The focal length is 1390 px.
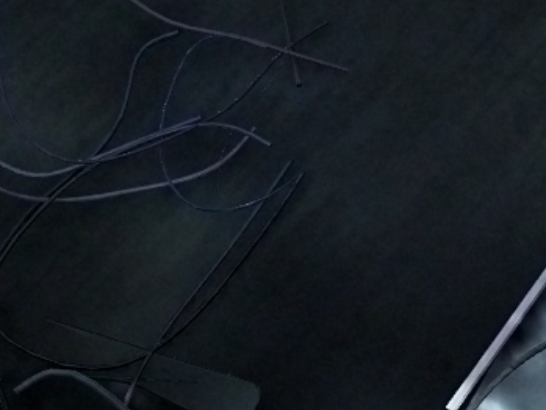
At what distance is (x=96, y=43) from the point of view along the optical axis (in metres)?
1.770

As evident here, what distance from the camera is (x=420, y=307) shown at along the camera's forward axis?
1502 millimetres

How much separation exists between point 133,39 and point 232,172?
0.249 m

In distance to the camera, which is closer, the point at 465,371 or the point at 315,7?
the point at 465,371

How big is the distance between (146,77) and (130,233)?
22.2 centimetres

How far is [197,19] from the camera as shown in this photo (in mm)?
1759

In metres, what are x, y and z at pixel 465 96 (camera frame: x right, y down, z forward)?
(0.225, -0.127, 1.628)

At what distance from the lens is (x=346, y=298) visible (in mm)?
1524

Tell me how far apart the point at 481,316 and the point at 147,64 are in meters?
0.542

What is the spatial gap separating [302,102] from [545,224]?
13.05 inches

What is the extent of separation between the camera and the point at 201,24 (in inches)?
69.07

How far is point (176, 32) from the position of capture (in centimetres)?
168.5

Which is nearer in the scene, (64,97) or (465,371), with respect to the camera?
(465,371)

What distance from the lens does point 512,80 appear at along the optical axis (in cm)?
162.7

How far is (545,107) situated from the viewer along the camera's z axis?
160.0 cm

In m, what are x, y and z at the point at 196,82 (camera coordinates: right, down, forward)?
(-0.094, -0.151, 1.710)

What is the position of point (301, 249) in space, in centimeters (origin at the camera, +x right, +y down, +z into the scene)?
(3.2, 5.0, 156.5)

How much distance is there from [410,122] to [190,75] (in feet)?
0.938

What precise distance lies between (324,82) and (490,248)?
0.996 feet

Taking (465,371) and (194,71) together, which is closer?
(465,371)

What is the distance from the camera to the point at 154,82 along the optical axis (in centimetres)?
172.2
